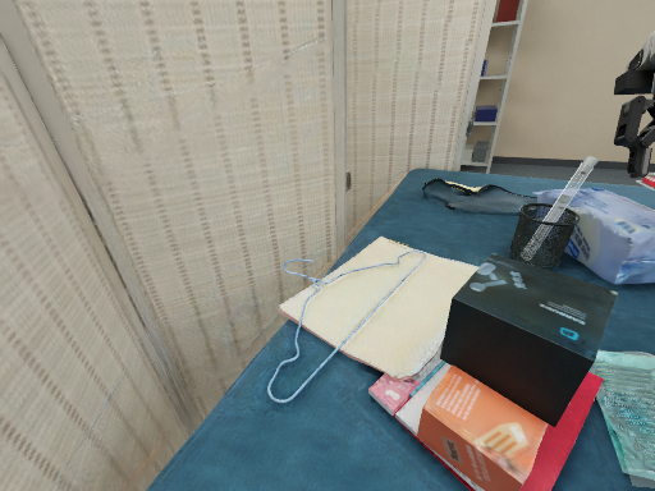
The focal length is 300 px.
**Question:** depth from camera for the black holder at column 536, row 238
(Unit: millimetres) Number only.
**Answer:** 531

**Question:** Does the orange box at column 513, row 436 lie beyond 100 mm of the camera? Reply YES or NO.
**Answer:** YES

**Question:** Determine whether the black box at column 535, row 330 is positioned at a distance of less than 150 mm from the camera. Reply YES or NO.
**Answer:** NO

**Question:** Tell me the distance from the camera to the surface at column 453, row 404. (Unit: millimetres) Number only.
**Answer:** 277

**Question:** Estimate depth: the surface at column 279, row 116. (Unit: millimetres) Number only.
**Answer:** 556

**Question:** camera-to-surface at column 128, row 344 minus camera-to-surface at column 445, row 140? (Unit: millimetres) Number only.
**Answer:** -478

